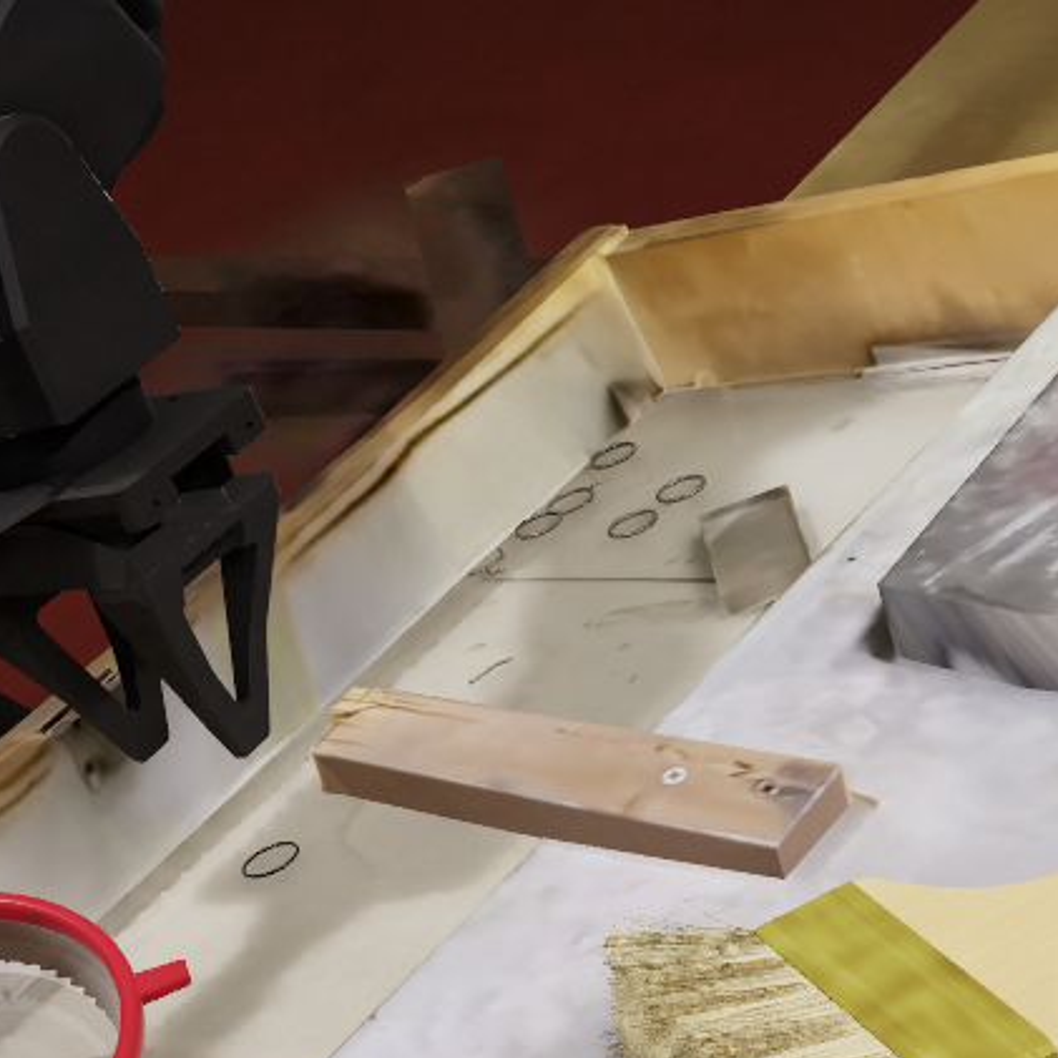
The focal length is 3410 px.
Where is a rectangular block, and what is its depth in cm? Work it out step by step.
Location: (760, 529)
Edge pixels: (711, 566), (803, 535)
Apparent size = √((803 - 711)² + (566 - 535)²) = 97 px
True size ≈ 3.1 cm
Distance = focal length × true size / apparent size = 3410 × 3.1 / 97 = 109.0 cm
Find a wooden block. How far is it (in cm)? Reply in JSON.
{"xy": [448, 762], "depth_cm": 77.9}
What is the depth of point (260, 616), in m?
0.995
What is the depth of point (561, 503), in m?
1.208
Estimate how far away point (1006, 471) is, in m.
0.802
